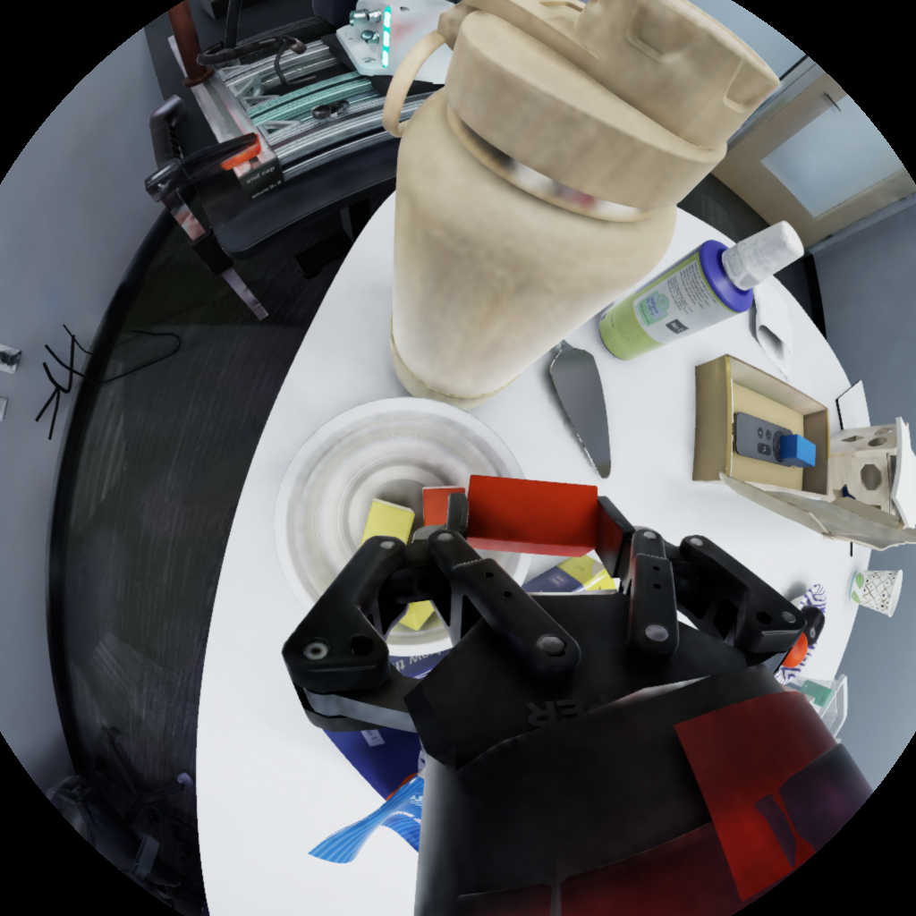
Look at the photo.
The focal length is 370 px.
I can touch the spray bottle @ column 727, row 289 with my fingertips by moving 129 millimeters to the right, 121 millimeters up and 33 millimeters forward.
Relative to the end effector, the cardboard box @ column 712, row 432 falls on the right.
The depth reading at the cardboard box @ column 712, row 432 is 288 millimeters.
